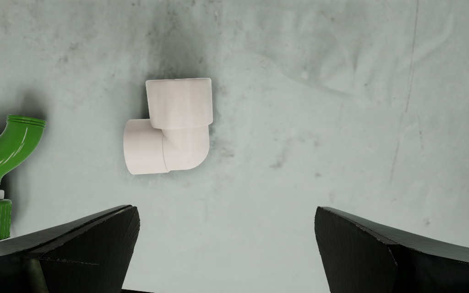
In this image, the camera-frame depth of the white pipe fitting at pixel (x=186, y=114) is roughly 15.7cm.
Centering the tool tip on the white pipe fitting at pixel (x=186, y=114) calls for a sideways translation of 2.1cm to the left.
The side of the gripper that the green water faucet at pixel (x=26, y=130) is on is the left.
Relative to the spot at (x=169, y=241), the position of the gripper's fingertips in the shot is higher.
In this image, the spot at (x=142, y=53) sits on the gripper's left.
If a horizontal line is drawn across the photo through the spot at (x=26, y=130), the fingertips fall below it.
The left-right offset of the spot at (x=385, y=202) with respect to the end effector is 10.4cm to the right.
